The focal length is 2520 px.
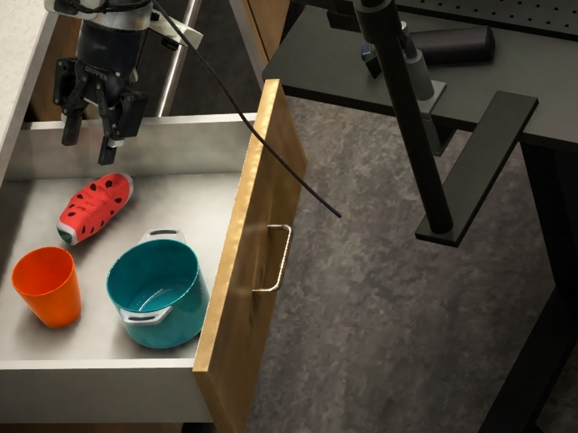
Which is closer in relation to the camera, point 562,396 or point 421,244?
point 562,396

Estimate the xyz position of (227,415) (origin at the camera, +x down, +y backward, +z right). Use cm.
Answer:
(22.6, -286.5, -7.0)

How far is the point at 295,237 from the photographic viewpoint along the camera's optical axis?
13.395 ft

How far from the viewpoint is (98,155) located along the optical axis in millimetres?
3201

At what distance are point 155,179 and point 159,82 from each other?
0.419 metres

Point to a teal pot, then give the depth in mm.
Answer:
[174, 286], 3065 mm

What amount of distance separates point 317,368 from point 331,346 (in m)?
0.045

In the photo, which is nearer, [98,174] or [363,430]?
[98,174]

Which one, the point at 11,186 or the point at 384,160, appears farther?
the point at 384,160

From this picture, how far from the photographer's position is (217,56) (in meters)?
3.847

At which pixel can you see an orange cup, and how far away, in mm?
[57, 283], 3090 mm

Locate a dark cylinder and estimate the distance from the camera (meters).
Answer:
(454, 43), 3.147 meters

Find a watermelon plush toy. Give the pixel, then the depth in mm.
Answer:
(98, 207), 3126 mm

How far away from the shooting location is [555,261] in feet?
12.151

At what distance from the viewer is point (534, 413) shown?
3624 millimetres

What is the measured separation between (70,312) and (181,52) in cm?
62.5

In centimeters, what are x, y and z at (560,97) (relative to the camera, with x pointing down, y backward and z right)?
(-14.6, -308.6, 33.3)

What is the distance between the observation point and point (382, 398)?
3811mm

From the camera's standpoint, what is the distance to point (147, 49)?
3.552m

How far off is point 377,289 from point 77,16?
108.6 cm

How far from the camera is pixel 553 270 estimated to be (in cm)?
372.1
